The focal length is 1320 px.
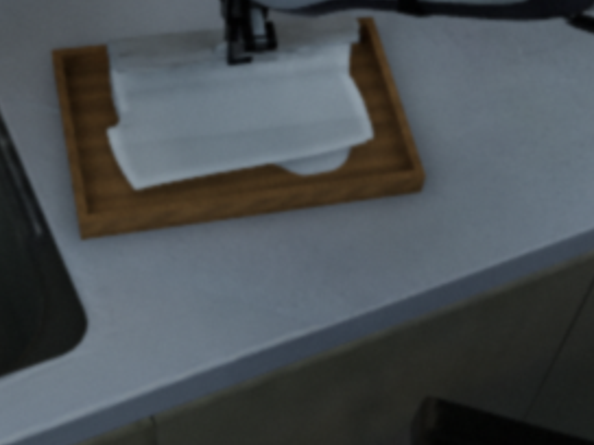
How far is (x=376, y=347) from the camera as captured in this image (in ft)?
3.965

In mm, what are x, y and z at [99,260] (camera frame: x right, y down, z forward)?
(-164, 32, 1112)

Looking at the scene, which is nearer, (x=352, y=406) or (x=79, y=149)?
(x=79, y=149)

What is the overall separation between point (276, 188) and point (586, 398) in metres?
0.652

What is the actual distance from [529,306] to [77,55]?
19.47 inches

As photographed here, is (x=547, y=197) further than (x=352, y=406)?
No

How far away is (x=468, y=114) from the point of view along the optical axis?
1230 mm

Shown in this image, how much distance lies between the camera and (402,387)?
131.8 cm

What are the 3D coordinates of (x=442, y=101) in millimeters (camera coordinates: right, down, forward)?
(137, -114, 1237)

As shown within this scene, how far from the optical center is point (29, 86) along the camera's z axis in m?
1.208

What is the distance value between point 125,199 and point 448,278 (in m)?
0.285

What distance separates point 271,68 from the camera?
1189mm

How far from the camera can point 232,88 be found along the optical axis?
3.887 feet

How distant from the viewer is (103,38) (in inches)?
49.09

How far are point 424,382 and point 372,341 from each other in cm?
16.3

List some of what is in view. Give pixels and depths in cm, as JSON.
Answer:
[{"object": "wooden tray", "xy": [180, 212], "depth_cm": 112.0}, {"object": "white serviette", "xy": [313, 114], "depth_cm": 118.7}]

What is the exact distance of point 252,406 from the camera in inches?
46.96

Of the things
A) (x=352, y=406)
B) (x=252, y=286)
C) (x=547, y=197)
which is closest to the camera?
(x=252, y=286)
